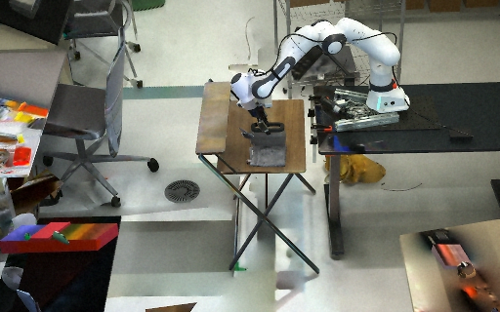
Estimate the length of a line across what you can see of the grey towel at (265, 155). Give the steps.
Real span ≈ 18.8 cm
Opposite edges: (250, 155), (286, 155)
Span in the image = 286 - 250 = 36 px
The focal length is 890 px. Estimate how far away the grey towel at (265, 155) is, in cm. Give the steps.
Depth = focal length · real span / span in the image = 890 · 18.8 / 36 = 464.8 cm
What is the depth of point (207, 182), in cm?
549.1
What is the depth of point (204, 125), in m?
4.55
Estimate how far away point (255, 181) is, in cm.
547.8
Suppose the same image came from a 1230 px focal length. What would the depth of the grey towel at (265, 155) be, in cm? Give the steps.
Depth = focal length · real span / span in the image = 1230 · 18.8 / 36 = 642.3 cm
